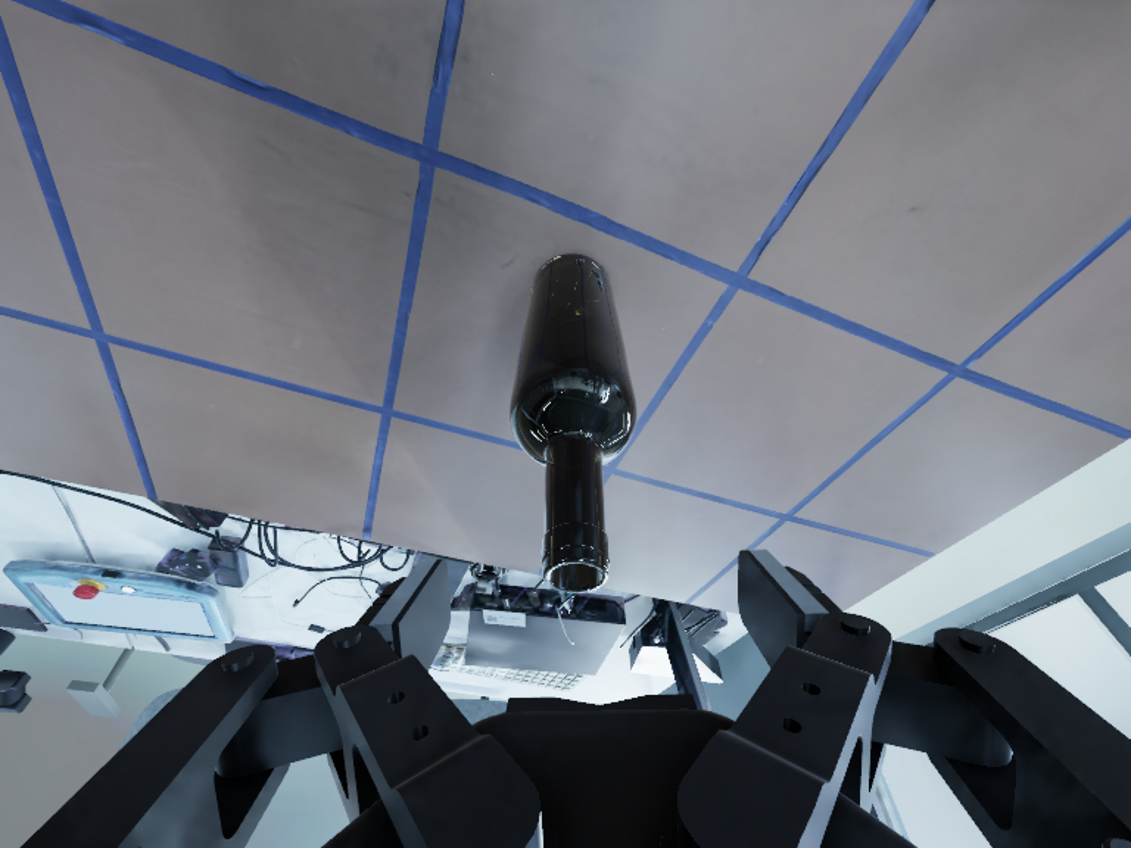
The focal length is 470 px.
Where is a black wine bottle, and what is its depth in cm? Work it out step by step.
Pixel: (595, 408)
Endpoints: (509, 412), (633, 433)
Size in the image = sqrt((633 - 509)^2 + (433 - 412)^2) = 126 px
Physical size: about 6.7 cm
Depth = focal length * physical size / size in the image = 470 * 6.7 / 126 = 25.0 cm
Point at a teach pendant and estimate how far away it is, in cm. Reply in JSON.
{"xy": [152, 605], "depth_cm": 84.6}
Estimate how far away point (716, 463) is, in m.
0.514
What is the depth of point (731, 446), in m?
0.497
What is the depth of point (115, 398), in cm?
45.3
